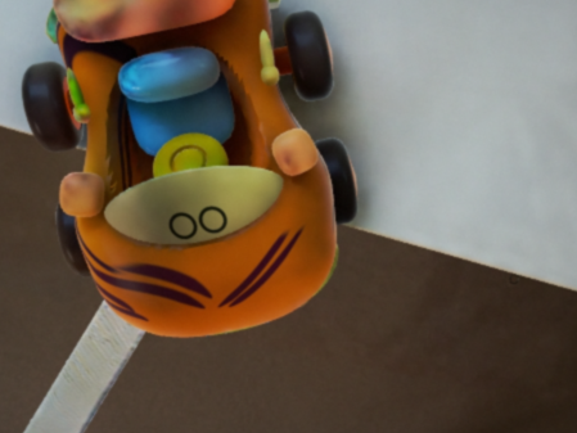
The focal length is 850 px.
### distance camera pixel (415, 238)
12.1 inches

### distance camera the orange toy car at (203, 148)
9.9 inches

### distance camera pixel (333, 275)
54.8 inches

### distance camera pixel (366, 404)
56.0 inches

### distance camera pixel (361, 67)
11.8 inches

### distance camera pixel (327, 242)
10.2 inches

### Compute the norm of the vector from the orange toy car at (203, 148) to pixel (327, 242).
1.8 inches

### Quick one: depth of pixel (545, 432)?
56.4 inches

